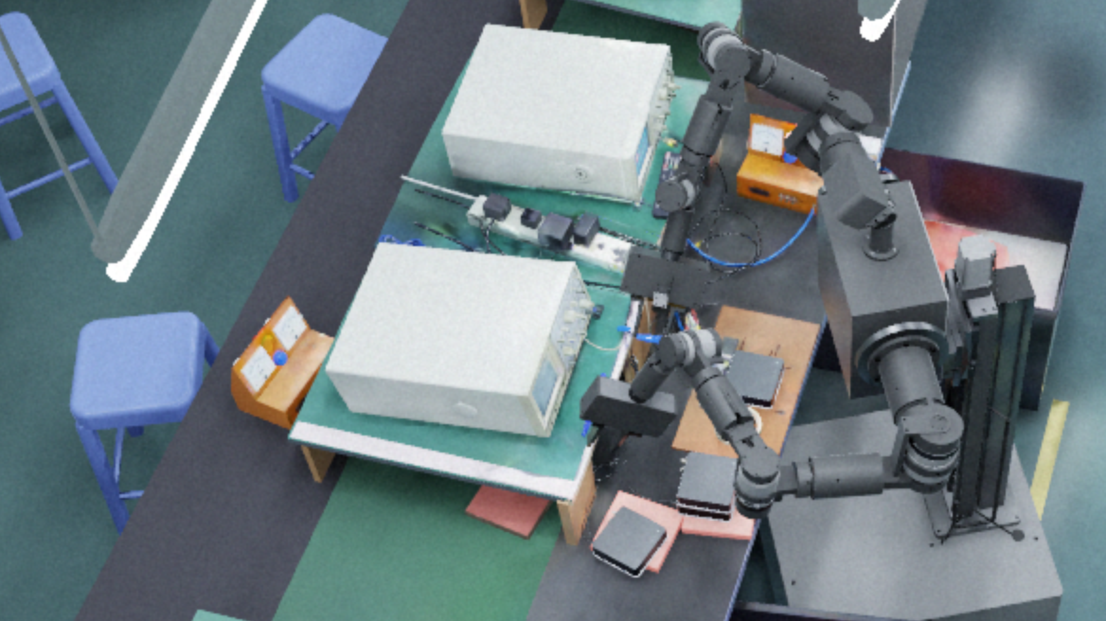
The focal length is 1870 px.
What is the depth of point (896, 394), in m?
3.216
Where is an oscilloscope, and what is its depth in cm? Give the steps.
Location: (481, 351)
Opposite edges: (346, 321), (577, 352)
Apparent size = sqrt((577 - 346)^2 + (352 - 321)^2) = 233 px
Real size ≈ 44.3 cm
Distance = focal length * real size / apparent size = 1870 * 44.3 / 233 = 355.5 cm
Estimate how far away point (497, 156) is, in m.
3.831
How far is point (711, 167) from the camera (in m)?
4.118
